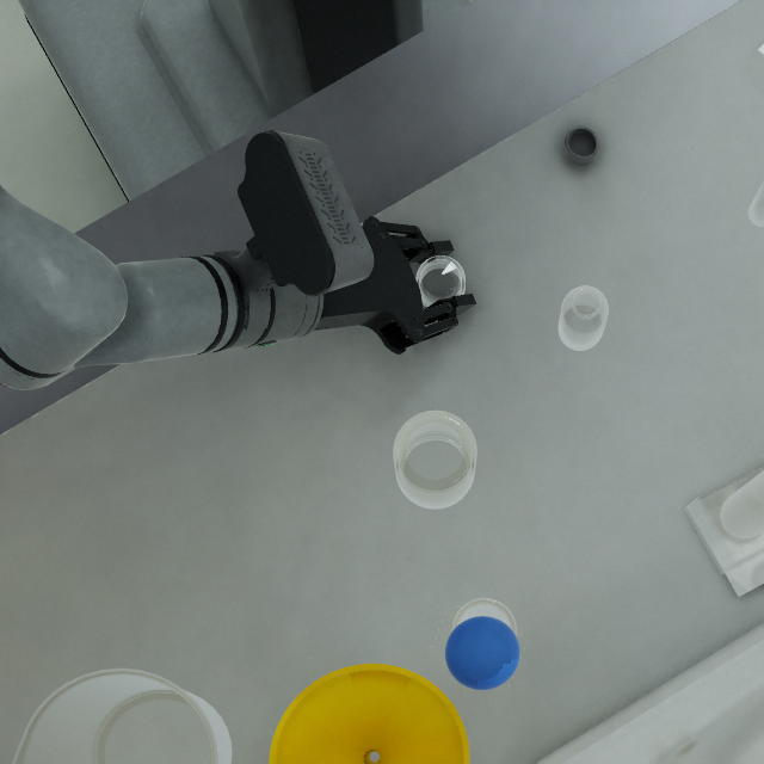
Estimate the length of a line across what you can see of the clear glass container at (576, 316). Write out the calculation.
Actual span ≈ 3.0 cm
Edge pixels: (560, 312), (605, 323)
Span in pixels = √((605 - 560)² + (323 - 312)²) = 46 px
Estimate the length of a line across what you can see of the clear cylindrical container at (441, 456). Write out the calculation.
Actual span ≈ 5.2 cm
Edge pixels: (393, 460), (476, 460)
Span in pixels = 476 - 393 = 83 px
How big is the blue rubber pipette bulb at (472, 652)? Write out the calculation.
Actual span ≈ 3.4 cm
Edge pixels: (445, 652), (520, 652)
Span in pixels = 520 - 445 = 75 px
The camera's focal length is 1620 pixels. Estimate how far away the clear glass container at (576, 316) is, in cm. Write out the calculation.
Distance = focal length × actual span / span in pixels = 1620 × 3.0 / 46 = 105.7 cm
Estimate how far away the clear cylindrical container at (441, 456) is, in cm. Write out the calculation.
Distance = focal length × actual span / span in pixels = 1620 × 5.2 / 83 = 101.5 cm
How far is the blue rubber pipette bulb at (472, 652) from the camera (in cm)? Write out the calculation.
Distance = focal length × actual span / span in pixels = 1620 × 3.4 / 75 = 73.4 cm
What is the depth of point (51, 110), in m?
1.976
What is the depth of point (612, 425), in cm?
110.6
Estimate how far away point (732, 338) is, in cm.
111.5
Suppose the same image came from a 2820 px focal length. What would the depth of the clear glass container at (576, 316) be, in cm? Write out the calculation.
Distance = focal length × actual span / span in pixels = 2820 × 3.0 / 46 = 183.9 cm
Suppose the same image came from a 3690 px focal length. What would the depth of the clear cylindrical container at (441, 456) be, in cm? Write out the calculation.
Distance = focal length × actual span / span in pixels = 3690 × 5.2 / 83 = 231.2 cm
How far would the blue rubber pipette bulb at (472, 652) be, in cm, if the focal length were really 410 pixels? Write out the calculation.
Distance = focal length × actual span / span in pixels = 410 × 3.4 / 75 = 18.6 cm
